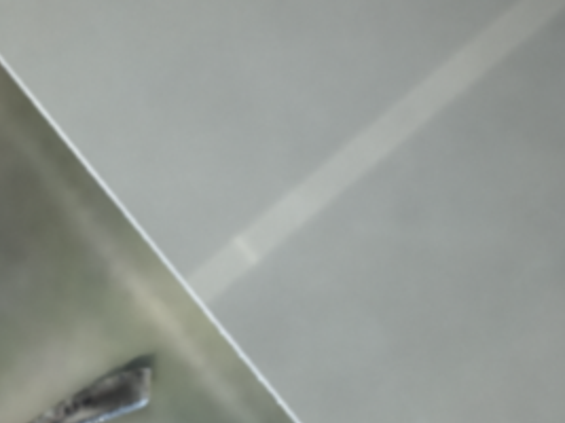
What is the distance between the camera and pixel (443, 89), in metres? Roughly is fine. 0.41 metres.
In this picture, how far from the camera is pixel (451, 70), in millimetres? 406 millimetres, roughly.
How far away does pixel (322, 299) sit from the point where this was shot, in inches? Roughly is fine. I'd say 16 inches.
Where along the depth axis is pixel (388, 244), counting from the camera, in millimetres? I'd say 409 millimetres.
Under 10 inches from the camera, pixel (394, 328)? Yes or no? no
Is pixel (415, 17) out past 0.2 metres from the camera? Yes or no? yes
